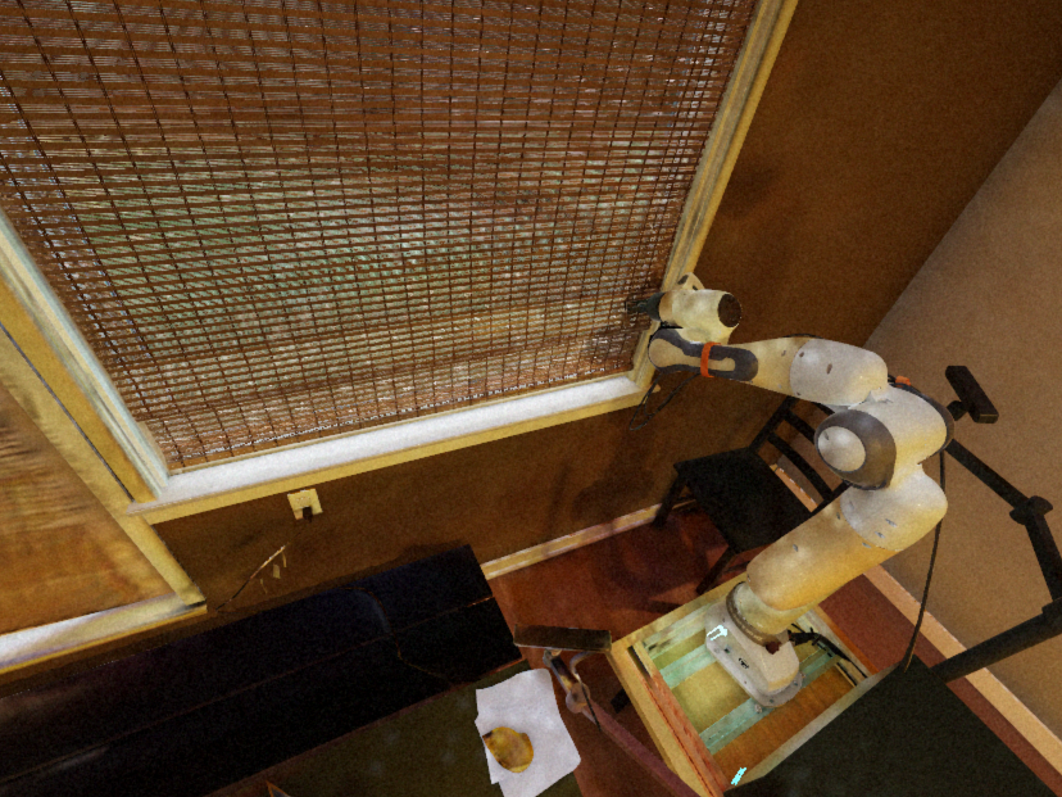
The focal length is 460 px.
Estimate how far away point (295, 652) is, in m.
1.320
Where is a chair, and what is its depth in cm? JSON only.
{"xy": [758, 516], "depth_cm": 182.7}
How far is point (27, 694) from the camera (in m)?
1.195
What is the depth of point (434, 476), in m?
1.436
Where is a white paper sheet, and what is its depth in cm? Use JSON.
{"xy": [532, 691], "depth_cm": 104.6}
